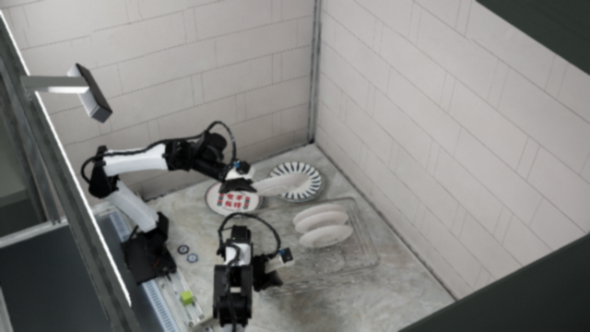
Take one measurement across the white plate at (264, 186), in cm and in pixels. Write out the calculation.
Actual size ~ 17.0 cm
Edge pixels: (255, 189), (308, 179)
Apparent size = sqrt((308 - 255)**2 + (189 - 179)**2) = 54 px
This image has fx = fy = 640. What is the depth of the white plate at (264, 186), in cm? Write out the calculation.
Distance = focal length * actual size / apparent size = 640 * 17.0 / 54 = 201.5 cm
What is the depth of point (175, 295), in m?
2.015
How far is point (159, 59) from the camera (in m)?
2.069
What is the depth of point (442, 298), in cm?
203.5
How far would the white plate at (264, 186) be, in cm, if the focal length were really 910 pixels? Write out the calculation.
Distance = focal length * actual size / apparent size = 910 * 17.0 / 54 = 286.5 cm
